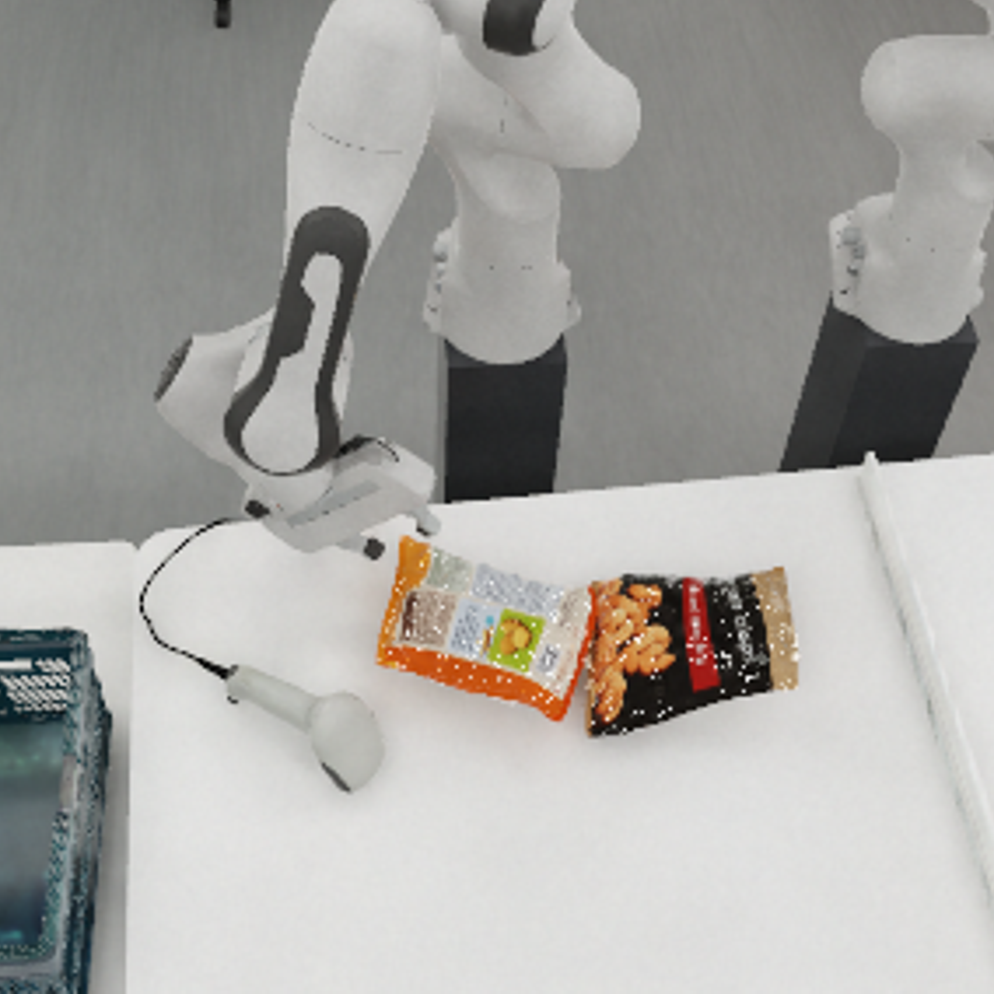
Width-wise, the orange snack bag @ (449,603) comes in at 0.13 meters.
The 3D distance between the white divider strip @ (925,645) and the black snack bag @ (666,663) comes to 0.27 meters.
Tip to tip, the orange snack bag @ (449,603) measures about 0.20 meters.
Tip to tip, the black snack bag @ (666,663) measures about 0.20 meters.
